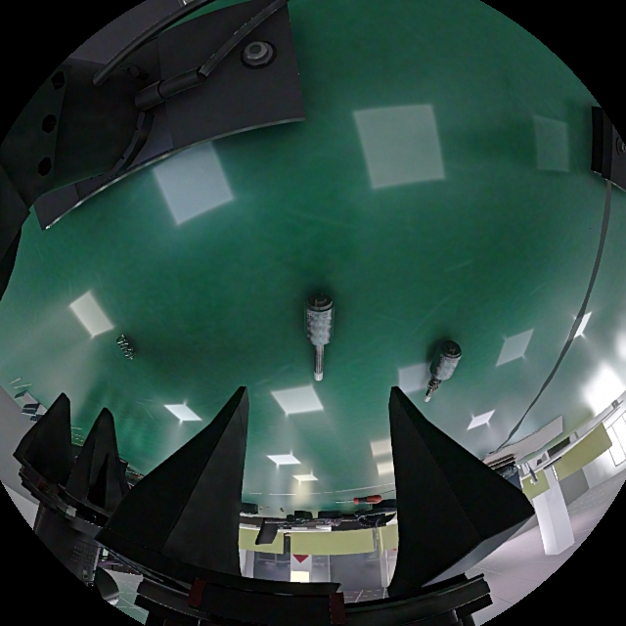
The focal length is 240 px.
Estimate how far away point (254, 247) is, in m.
0.15
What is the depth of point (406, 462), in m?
0.08
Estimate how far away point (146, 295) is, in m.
0.17
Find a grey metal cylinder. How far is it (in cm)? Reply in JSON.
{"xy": [322, 325], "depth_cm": 16.2}
